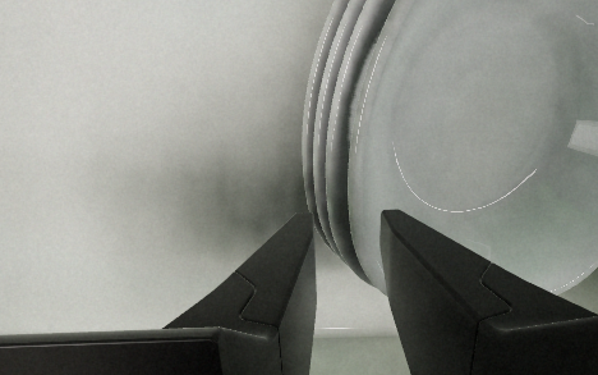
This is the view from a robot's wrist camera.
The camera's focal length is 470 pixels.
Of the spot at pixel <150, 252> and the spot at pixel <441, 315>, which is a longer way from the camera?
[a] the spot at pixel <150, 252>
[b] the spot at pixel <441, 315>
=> [a] the spot at pixel <150, 252>
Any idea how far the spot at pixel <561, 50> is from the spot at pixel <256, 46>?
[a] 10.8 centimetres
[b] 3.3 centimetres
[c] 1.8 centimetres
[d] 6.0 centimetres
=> [a] 10.8 centimetres
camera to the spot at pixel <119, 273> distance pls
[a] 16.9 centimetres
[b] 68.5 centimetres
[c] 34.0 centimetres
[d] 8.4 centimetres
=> [a] 16.9 centimetres
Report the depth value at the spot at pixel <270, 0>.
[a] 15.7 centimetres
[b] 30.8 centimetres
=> [a] 15.7 centimetres
